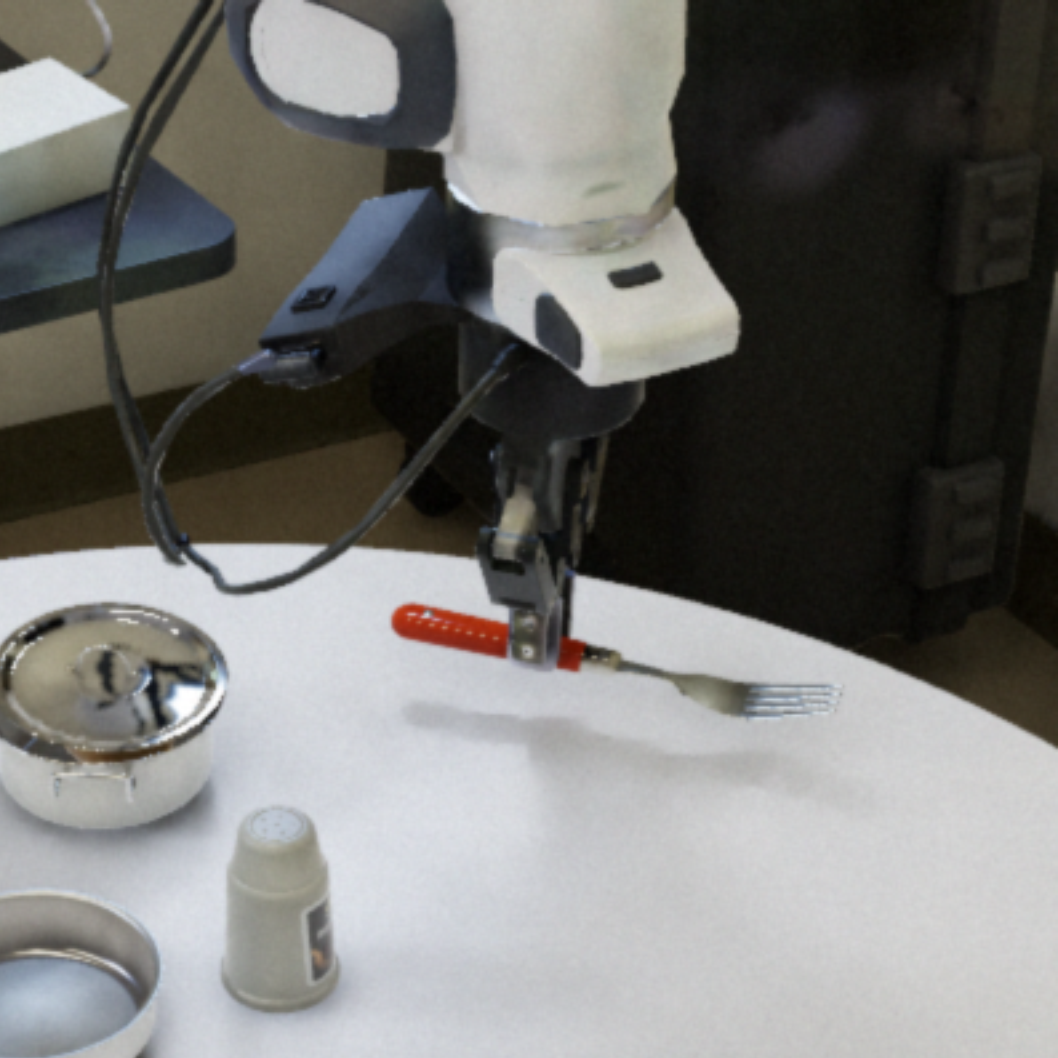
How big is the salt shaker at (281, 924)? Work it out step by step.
True size ~ 7.9 cm
Edges: (281, 804), (281, 1012)
Apparent size = 1012 - 804 = 208 px
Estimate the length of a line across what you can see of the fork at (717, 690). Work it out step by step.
True size ~ 11.9 cm
Edges: (557, 662), (836, 711)
Apparent size = sqrt((836 - 557)**2 + (711 - 662)**2) = 283 px
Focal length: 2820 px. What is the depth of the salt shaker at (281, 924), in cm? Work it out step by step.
Distance = focal length * true size / apparent size = 2820 * 7.9 / 208 = 107.1 cm
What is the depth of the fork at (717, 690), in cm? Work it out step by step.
Distance = focal length * true size / apparent size = 2820 * 11.9 / 283 = 118.6 cm
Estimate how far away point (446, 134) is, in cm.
106.1
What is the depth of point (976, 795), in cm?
116.2
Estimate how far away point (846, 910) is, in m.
1.102
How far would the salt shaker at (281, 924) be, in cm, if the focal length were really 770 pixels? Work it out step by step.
Distance = focal length * true size / apparent size = 770 * 7.9 / 208 = 29.2 cm
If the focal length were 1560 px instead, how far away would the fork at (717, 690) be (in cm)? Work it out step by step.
Distance = focal length * true size / apparent size = 1560 * 11.9 / 283 = 65.6 cm
